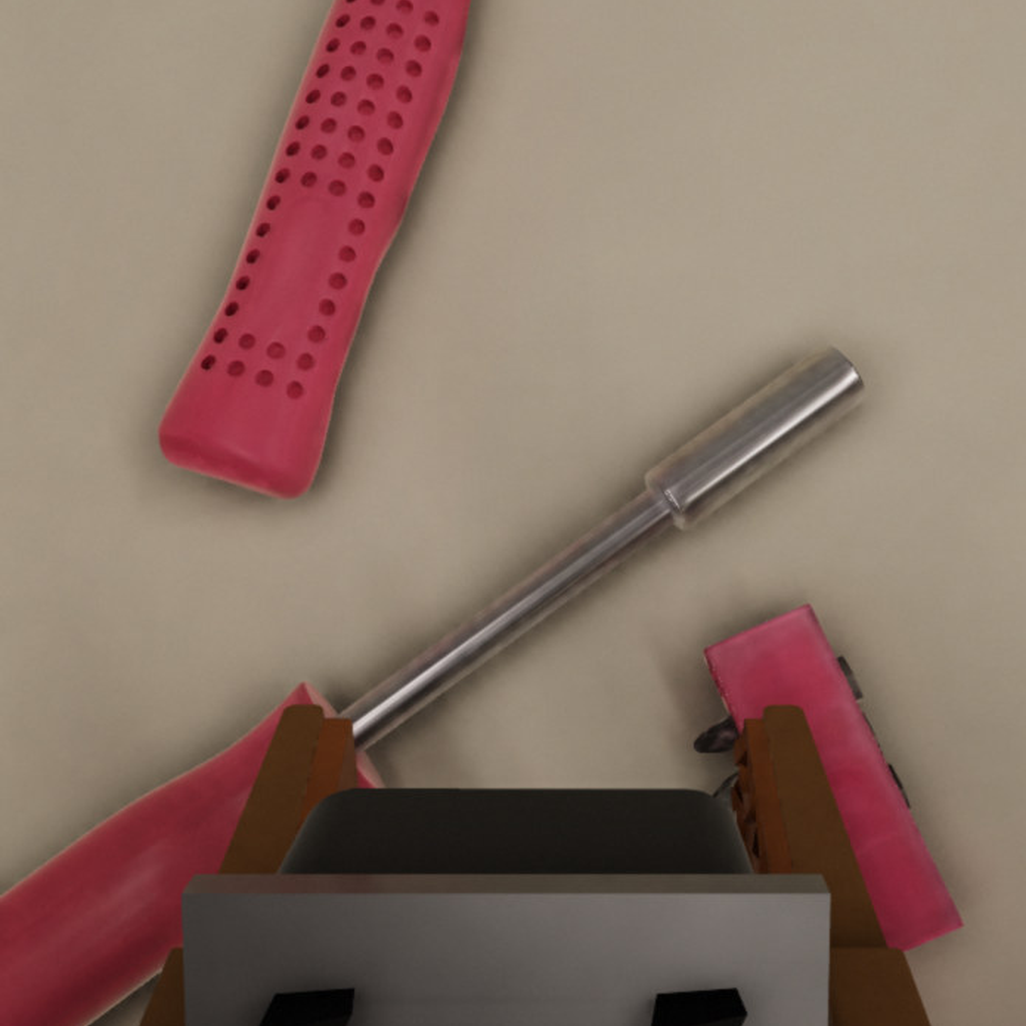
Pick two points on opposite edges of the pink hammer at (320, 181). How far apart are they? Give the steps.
Actual span ≈ 2.2 cm
Opposite edges: (271, 164), (405, 212)
Span in the image = √((405 − 271)² + (212 − 164)²) = 142 px
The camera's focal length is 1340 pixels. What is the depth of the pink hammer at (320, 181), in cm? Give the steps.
Depth = focal length × actual span / span in the image = 1340 × 2.2 / 142 = 20.8 cm
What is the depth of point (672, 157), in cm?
21.6
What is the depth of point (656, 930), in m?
0.056
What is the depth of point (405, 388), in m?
0.210
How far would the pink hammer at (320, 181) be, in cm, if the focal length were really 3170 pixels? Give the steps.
Depth = focal length × actual span / span in the image = 3170 × 2.2 / 142 = 49.1 cm
